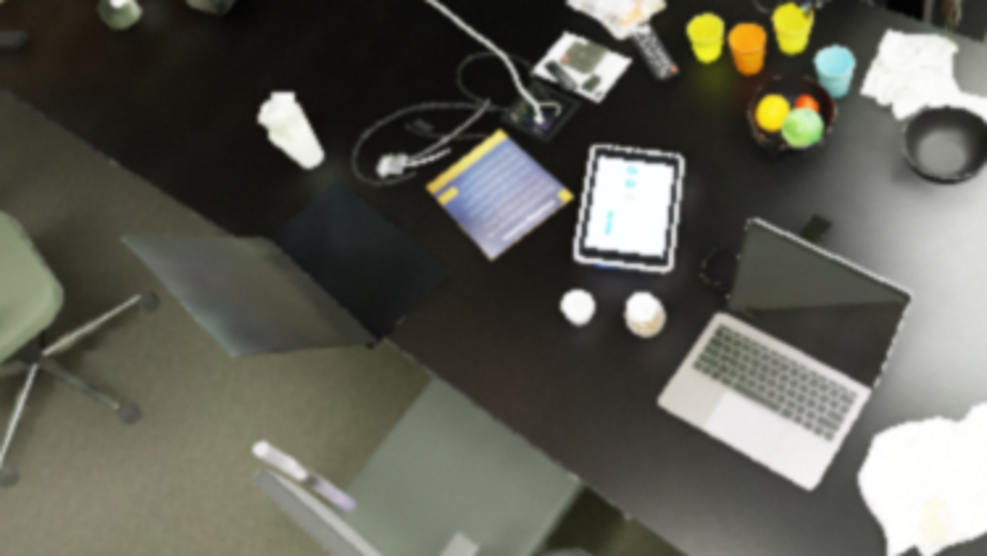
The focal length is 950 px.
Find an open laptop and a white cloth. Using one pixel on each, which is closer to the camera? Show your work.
Open laptop: at (764, 386), depth ~ 166.8 cm
White cloth: at (904, 85), depth ~ 193.8 cm
Comparison: 166.8 < 193.8
Closer to the camera: open laptop
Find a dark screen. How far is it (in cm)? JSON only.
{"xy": [325, 272], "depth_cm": 197.6}
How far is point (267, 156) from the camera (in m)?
2.187
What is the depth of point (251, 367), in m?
2.749
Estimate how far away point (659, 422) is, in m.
1.676
